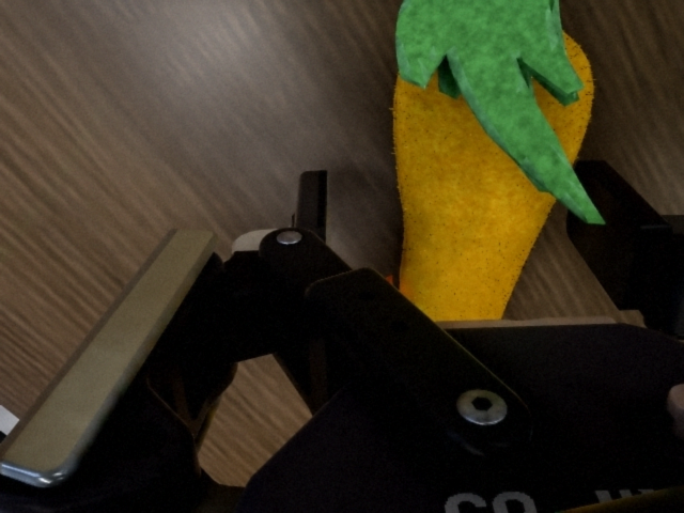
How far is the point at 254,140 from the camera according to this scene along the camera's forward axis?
17.1cm

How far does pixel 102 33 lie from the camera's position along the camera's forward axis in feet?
0.517

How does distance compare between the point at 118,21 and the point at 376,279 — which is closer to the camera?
the point at 376,279

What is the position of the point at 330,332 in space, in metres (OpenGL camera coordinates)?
(-0.002, -0.012, -0.096)

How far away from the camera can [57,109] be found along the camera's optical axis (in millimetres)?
167

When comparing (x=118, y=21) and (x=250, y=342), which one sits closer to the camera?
(x=250, y=342)

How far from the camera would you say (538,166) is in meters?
0.100

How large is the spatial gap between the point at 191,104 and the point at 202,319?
0.241 ft

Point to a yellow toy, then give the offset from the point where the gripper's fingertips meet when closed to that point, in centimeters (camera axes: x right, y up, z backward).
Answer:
[493, 107], offset (-0.4, 0.6, 6.8)

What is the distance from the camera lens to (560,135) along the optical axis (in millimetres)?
134

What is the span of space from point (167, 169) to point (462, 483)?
0.426 feet

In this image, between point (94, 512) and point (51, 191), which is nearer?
point (94, 512)

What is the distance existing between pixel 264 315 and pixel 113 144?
0.267 feet

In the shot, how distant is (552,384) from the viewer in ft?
0.285

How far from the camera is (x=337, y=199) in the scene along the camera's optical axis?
0.179 metres

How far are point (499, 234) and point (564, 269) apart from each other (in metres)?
0.051

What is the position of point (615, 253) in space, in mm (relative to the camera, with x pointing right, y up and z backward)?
(60, 1, -139)

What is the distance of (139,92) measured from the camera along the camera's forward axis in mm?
165
